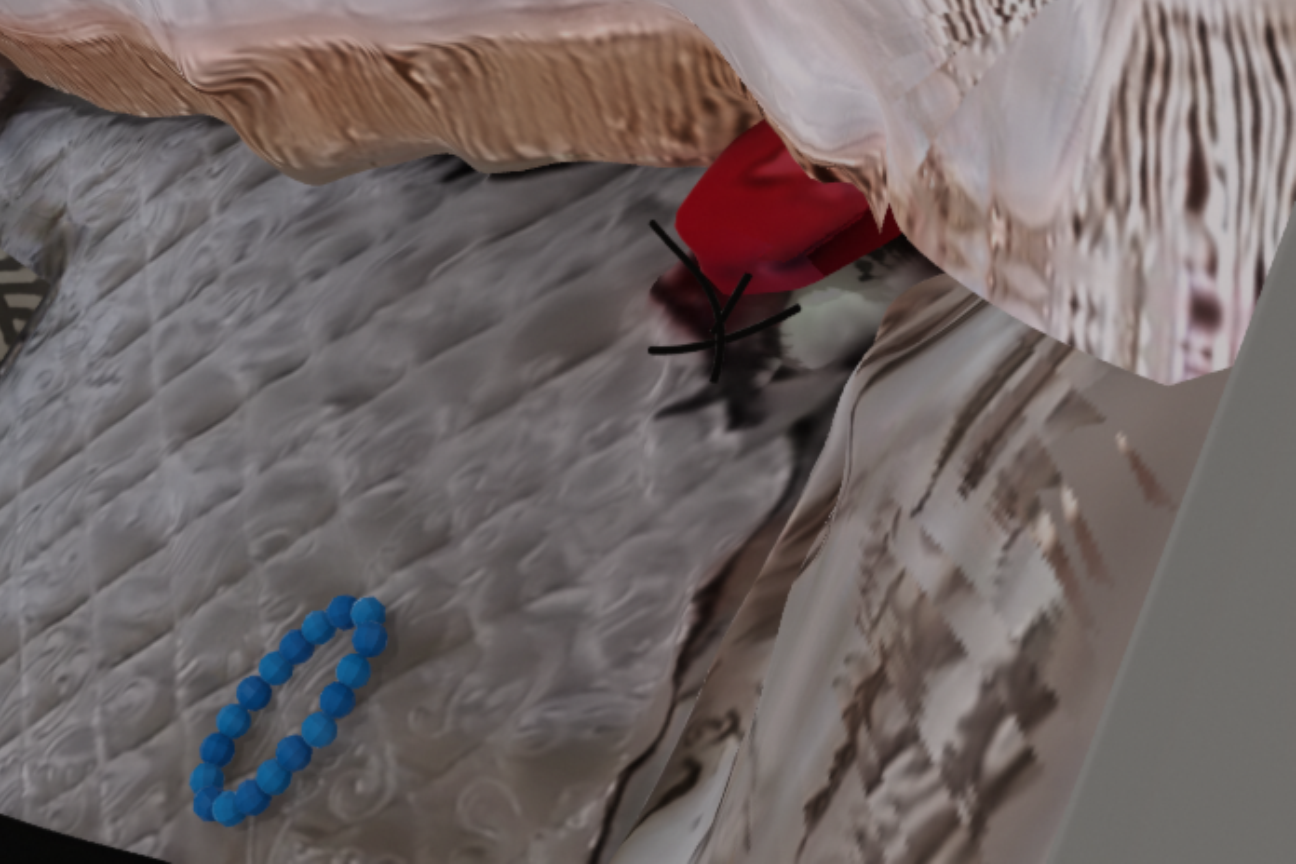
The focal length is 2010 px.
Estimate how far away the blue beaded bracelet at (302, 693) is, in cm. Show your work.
Physical size ≈ 8.1 cm
Endpoints: (194, 811), (383, 607)
Size in the image = √((383 − 194)² + (811 − 607)²) = 278 px
Distance from the camera = focal length × physical size / size in the image = 2010 × 8.1 / 278 = 58.6 cm
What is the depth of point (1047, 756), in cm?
33.4
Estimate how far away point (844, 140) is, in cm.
51.3
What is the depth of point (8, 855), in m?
0.620
